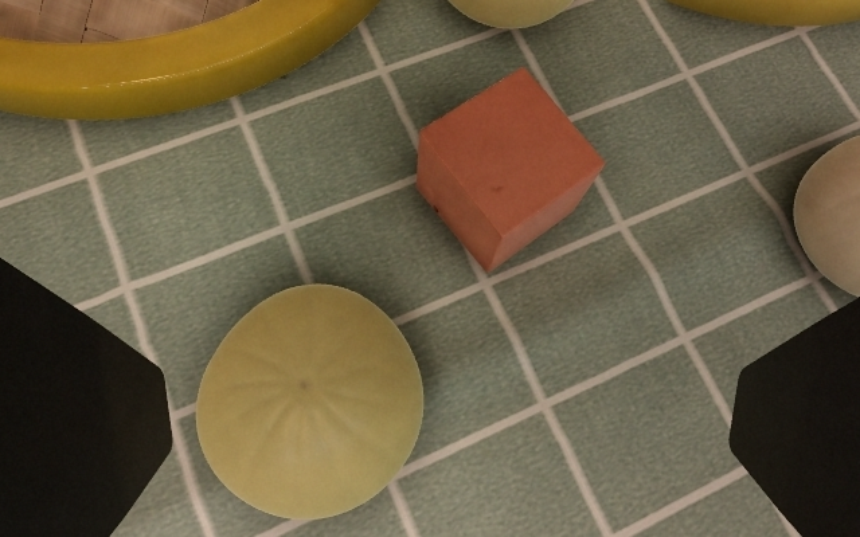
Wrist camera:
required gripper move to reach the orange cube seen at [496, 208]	right: 0.014 metres, up: 0.010 metres, forward: 0.079 metres
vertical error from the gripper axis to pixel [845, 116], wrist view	up: 0.029 metres
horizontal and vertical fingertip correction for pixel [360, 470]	left: 0.018 metres, down: 0.042 metres
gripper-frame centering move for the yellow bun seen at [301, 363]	left: 0.031 metres, down: 0.019 metres
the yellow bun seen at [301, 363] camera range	0.137 metres
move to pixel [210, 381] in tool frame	left: 0.053 metres, down: 0.026 metres, forward: 0.057 metres
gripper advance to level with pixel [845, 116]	0.143 metres
